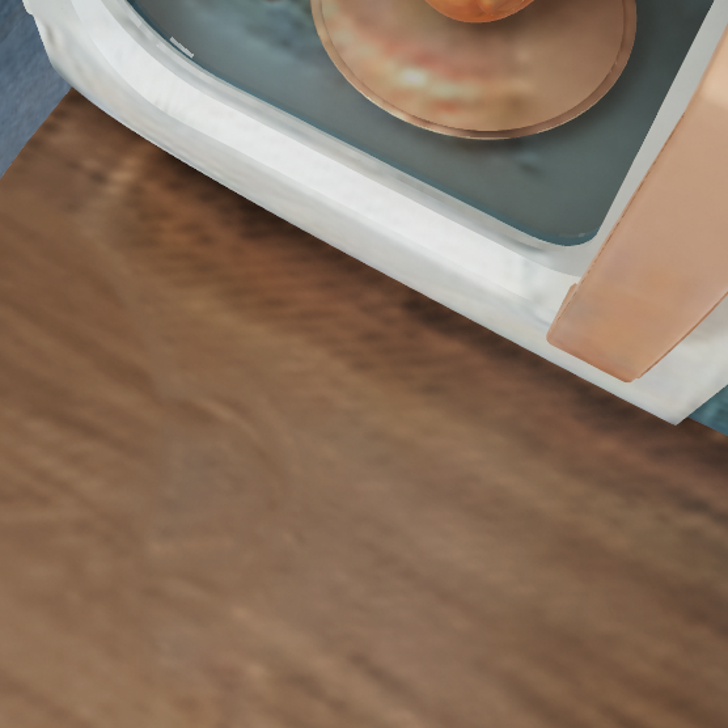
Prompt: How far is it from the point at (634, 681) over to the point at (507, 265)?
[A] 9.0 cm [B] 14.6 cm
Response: A

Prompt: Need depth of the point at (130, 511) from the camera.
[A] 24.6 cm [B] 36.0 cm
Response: A

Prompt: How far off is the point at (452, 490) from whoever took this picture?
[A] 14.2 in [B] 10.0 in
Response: B

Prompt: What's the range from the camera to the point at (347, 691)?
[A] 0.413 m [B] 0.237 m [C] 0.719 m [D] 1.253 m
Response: B

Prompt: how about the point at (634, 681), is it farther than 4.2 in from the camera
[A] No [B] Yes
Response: B

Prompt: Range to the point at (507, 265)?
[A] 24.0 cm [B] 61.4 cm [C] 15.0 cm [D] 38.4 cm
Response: A

